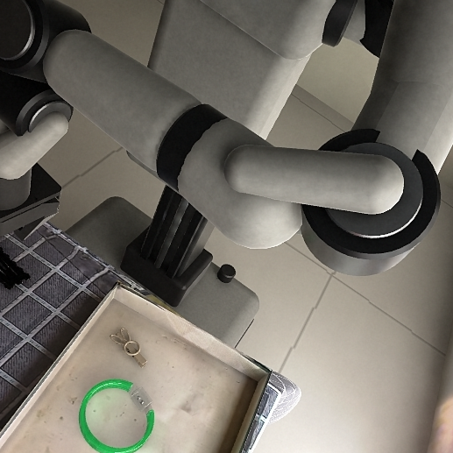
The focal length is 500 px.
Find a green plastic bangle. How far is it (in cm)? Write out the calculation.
Position in the image: (138, 399)
Edge pixels: (79, 417), (154, 417)
Size in the image = 154 - 79 = 75 px
True size ≈ 7.4 cm
Depth = focal length × true size / size in the image = 500 × 7.4 / 75 = 49.3 cm
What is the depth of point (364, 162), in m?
0.291
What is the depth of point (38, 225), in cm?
54.2
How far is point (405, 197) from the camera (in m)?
0.308
